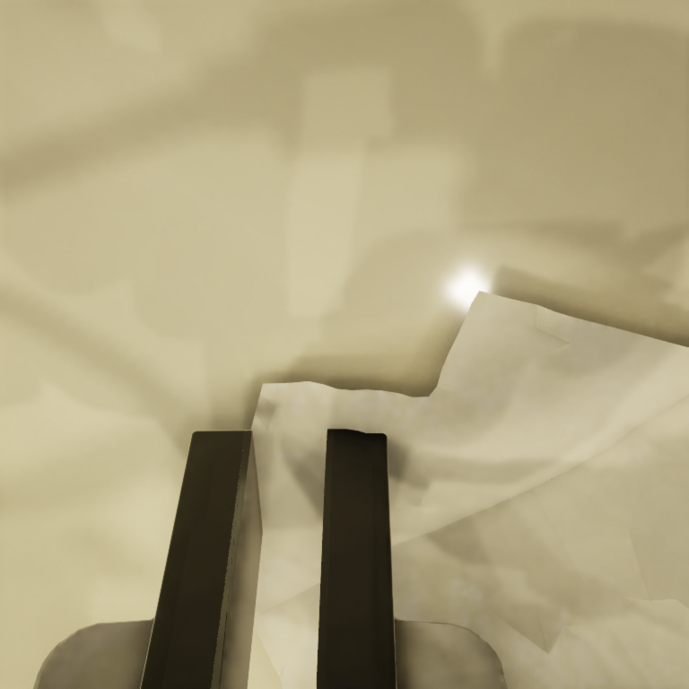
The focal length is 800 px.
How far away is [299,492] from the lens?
0.12m

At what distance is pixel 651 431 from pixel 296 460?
1.89 inches

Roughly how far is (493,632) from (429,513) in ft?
0.06

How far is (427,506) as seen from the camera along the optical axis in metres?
0.11

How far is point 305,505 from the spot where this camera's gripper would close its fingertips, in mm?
6

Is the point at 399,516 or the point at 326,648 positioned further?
the point at 399,516

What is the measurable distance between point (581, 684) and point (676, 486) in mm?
29

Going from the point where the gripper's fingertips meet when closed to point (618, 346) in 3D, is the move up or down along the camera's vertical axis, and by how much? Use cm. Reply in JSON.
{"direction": "up", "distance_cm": 1.8}

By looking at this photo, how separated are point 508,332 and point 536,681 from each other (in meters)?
0.05

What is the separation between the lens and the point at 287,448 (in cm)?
11.1

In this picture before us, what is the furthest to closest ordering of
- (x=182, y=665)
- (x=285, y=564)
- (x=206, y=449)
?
1. (x=285, y=564)
2. (x=206, y=449)
3. (x=182, y=665)

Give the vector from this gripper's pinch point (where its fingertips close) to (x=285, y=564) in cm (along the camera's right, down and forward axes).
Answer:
(-0.2, 1.6, 1.2)

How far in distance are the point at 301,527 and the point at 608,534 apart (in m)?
0.04

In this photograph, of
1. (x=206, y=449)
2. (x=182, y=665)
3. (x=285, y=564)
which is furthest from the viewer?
(x=285, y=564)

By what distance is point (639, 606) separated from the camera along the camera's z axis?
0.10 meters

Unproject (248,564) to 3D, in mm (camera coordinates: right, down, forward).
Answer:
(-12, 28, 103)

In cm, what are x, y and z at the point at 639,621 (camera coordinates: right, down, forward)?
(3.9, 3.6, 10.5)

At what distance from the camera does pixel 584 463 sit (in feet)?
0.35

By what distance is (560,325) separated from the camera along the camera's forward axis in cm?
9.9

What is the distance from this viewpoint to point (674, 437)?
0.10m

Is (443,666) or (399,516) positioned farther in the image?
(399,516)

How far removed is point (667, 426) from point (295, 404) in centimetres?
4.9

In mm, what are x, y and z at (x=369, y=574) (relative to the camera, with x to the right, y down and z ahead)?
(3, 26, 89)

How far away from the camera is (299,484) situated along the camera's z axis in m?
0.12

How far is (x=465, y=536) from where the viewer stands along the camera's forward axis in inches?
4.49

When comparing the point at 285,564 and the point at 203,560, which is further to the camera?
the point at 285,564
